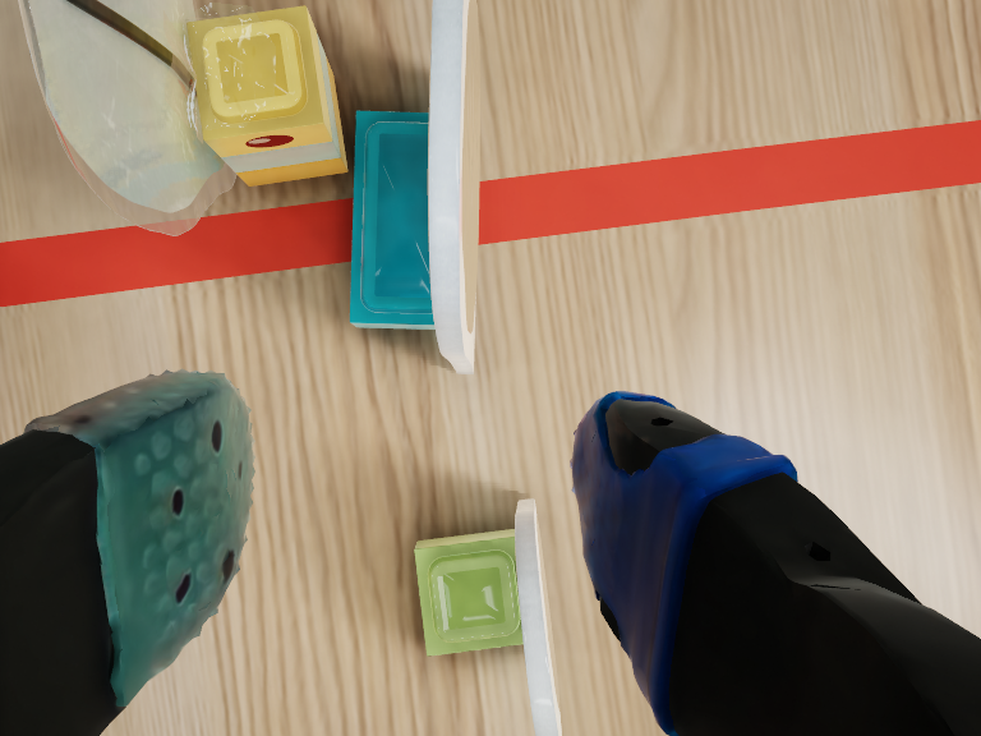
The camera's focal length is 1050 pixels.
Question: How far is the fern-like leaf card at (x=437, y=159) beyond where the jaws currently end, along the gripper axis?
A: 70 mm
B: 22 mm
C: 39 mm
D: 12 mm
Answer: A

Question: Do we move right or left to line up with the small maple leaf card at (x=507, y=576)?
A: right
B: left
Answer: A

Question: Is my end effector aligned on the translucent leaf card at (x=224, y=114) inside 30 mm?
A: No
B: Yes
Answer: A

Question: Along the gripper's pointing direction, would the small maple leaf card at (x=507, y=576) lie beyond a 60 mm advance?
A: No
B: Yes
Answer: B

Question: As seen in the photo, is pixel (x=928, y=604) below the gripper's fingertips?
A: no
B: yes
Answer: B

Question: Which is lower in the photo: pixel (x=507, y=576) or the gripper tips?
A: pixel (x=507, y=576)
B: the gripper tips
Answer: A

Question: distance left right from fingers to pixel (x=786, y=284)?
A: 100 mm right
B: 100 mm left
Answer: A

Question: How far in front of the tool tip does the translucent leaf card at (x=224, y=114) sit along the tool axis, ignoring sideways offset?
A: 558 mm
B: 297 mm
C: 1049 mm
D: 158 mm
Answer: D

